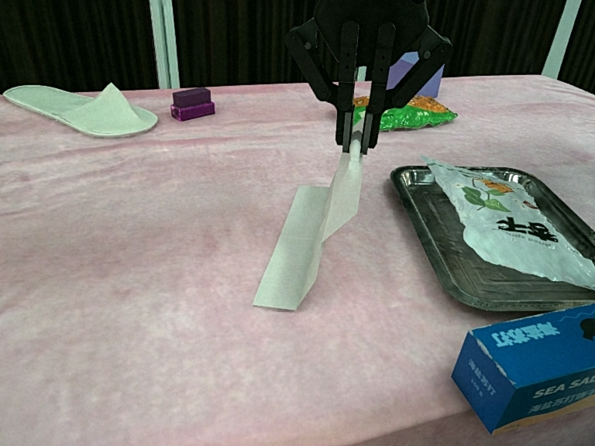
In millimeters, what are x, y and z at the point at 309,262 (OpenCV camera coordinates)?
(11, 37, 416)

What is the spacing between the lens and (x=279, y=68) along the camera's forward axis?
1.22m

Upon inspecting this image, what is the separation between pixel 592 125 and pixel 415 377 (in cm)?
68.1

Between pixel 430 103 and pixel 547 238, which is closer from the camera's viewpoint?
pixel 547 238

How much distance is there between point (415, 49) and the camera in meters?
1.24

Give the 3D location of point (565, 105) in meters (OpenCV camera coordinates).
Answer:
(0.516, -0.226, 0.859)

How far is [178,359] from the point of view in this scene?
1.071 feet

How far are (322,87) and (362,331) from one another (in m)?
0.20

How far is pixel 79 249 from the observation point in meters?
0.43

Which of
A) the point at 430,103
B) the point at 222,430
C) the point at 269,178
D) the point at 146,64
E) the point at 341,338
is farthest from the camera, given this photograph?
the point at 146,64

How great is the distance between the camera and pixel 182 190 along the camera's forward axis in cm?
53.0

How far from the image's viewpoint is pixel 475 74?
1.23 m

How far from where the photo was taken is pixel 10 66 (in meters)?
1.04

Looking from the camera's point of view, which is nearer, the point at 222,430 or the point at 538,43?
the point at 222,430

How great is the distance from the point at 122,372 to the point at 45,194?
28.8cm

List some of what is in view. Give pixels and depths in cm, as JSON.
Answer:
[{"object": "white snack bag", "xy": [510, 232], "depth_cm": 42.2}, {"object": "white slipper", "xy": [60, 108], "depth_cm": 71.5}, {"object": "white napkin", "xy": [298, 276], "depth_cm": 40.2}, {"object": "blue cracker box", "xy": [527, 386], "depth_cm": 26.3}, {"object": "purple block", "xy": [185, 104], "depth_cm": 70.0}]

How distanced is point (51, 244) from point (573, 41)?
1309 mm

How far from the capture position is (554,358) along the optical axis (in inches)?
11.01
